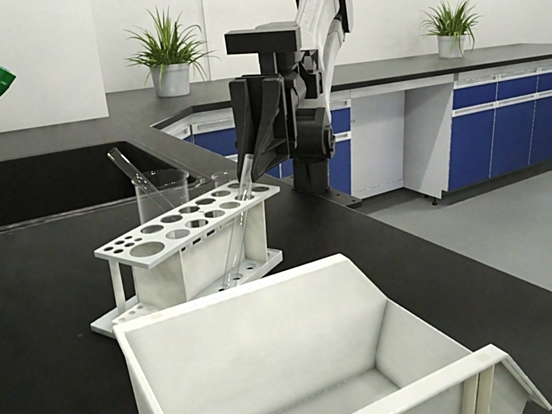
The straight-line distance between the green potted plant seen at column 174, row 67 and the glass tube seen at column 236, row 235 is 6 ft.
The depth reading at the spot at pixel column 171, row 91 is 7 ft.
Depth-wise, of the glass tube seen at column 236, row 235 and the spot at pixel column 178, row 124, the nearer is the glass tube seen at column 236, row 235.
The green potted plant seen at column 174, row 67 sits 7 ft from the camera.
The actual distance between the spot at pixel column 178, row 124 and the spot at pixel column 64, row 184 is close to 2 ft.
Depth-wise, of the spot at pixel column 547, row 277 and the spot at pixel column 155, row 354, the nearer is the spot at pixel column 155, row 354.
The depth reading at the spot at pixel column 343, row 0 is 3 ft.
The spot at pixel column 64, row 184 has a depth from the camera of 4 ft.
